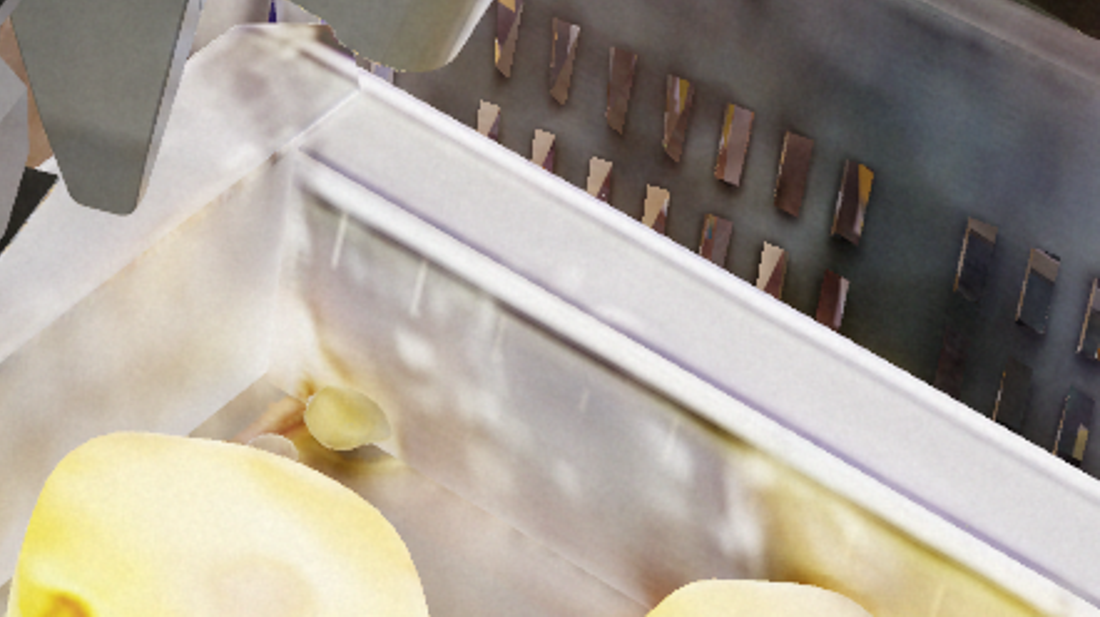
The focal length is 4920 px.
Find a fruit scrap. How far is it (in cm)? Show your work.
Location: (347, 414)
Edge pixels: (311, 435), (375, 403)
Apparent span = sqrt((375 - 311)**2 + (435 - 403)**2) = 72 px
Actual span ~ 1.2 cm
Distance from the camera = focal length * actual span / apparent span = 4920 * 1.2 / 72 = 82.0 cm
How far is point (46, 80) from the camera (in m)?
0.755
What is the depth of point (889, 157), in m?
1.229
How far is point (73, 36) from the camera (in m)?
0.750
